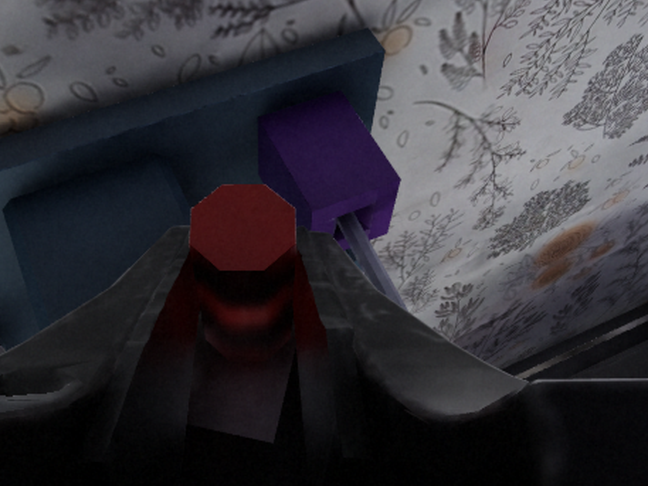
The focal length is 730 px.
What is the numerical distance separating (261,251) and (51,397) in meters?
0.059

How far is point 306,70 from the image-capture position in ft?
0.644

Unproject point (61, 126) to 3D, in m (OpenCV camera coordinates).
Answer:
(-0.066, -0.029, 0.180)

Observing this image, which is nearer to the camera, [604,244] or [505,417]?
[505,417]

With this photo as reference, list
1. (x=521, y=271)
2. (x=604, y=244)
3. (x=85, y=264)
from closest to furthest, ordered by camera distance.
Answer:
(x=85, y=264), (x=521, y=271), (x=604, y=244)

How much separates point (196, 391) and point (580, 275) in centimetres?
40.9

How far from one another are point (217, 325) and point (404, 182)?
165 millimetres

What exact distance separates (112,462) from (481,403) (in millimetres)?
37

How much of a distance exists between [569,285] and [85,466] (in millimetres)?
482

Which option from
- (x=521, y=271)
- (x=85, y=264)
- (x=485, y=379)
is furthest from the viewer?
(x=521, y=271)

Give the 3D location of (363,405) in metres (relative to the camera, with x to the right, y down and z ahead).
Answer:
(0.005, 0.020, 0.087)

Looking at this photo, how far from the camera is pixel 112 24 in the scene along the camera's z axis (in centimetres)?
16.8

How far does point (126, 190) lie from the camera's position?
0.605ft

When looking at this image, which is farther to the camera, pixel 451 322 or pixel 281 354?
pixel 451 322

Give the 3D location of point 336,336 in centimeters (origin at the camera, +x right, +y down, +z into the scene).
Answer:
(0.2, 1.2, 9.3)

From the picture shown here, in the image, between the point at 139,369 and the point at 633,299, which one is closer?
the point at 139,369

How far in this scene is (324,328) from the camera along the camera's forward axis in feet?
0.314

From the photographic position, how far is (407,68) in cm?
23.3

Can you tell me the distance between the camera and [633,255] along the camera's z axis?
52.1 centimetres

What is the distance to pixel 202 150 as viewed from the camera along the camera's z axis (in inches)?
7.88

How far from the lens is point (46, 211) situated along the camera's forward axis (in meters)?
0.179

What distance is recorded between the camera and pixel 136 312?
97mm
